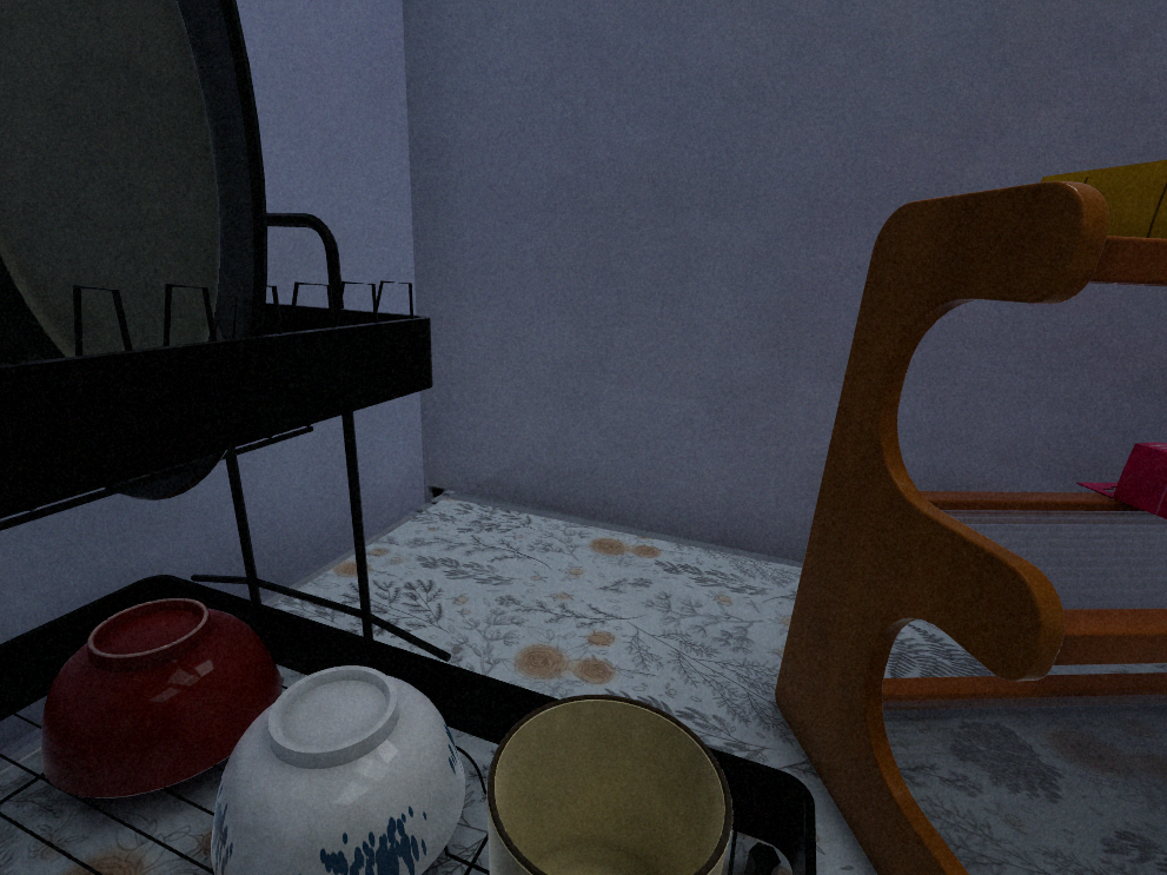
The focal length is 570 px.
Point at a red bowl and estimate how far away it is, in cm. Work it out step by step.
Pixel: (177, 658)
Edges: (81, 646), (219, 763)
Span in the image = sqrt((219 - 81)^2 + (763 - 646)^2) = 181 px
Real span: about 9.7 cm
Distance = focal length * real span / span in the image = 570 * 9.7 / 181 = 30.5 cm
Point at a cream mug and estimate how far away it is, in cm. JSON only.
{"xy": [569, 793], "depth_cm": 24.6}
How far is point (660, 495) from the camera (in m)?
0.653
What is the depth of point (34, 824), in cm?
29.0
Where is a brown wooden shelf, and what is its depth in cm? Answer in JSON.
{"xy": [1161, 830], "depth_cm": 29.3}
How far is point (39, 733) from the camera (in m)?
0.387
